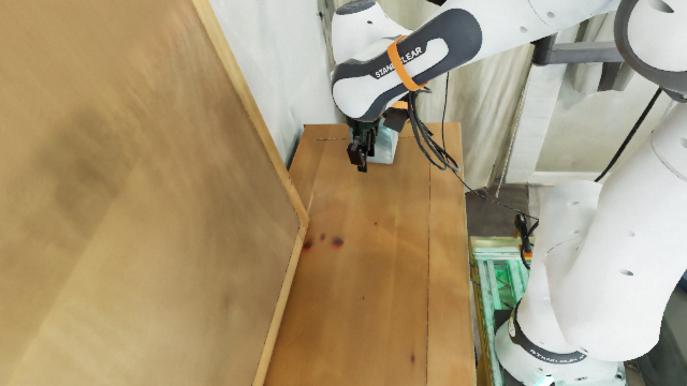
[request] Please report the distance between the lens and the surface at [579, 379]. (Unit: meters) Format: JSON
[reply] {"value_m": 0.695}
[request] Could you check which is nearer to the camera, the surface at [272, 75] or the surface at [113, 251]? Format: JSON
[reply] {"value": "surface at [113, 251]"}
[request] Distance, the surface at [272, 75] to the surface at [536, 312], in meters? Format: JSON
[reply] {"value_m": 0.832}
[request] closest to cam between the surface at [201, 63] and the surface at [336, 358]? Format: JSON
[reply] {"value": "surface at [201, 63]"}
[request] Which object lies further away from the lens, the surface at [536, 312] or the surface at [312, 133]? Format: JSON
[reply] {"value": "surface at [312, 133]"}
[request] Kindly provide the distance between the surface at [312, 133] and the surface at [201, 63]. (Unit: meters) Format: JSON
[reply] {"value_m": 0.655}
